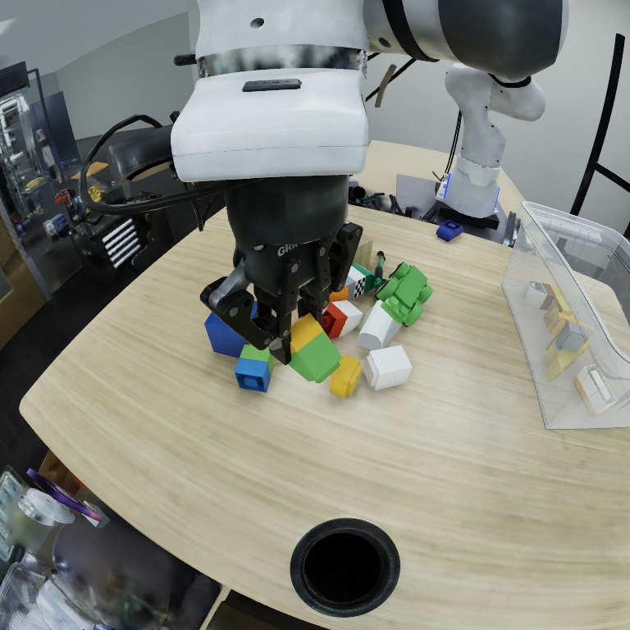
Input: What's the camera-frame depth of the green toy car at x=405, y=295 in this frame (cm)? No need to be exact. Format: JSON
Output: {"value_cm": 39}
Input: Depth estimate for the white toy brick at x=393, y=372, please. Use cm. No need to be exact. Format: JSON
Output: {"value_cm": 32}
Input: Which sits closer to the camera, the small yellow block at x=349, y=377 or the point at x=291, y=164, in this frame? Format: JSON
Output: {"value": "point at x=291, y=164"}
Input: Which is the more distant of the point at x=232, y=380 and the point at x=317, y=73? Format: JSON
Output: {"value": "point at x=232, y=380"}
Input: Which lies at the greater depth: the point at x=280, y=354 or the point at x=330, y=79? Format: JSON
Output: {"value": "point at x=280, y=354"}
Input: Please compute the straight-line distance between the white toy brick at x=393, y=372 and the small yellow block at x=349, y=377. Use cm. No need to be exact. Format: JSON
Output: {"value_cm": 5}
